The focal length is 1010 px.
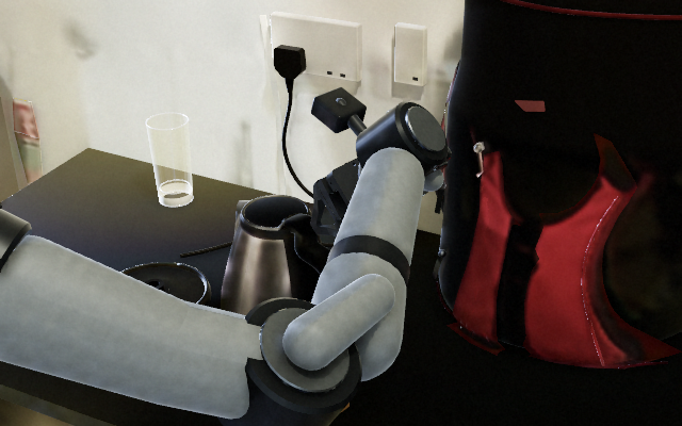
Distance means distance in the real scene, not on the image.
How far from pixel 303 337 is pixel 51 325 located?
0.498ft

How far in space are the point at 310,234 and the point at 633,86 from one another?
40.0cm

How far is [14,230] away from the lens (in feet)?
1.980

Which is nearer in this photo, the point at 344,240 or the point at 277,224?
the point at 344,240

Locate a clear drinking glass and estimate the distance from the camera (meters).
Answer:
(161, 138), 1.559 meters

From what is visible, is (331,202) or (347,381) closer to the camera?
(347,381)

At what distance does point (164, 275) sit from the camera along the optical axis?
4.668ft

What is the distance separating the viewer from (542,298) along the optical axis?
1.207 meters

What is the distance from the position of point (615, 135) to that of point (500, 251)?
194 mm

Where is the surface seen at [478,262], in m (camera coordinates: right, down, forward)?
(0.171, 0.061, 1.252)

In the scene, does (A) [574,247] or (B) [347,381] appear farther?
(A) [574,247]

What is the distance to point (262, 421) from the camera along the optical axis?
0.642m

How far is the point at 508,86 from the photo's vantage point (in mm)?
1199

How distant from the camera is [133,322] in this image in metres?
0.611

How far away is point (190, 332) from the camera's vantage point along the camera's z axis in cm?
62.4

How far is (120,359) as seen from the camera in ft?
1.996

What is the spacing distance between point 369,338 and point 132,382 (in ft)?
0.547

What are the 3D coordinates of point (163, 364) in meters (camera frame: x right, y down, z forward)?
(-0.108, 0.092, 0.615)
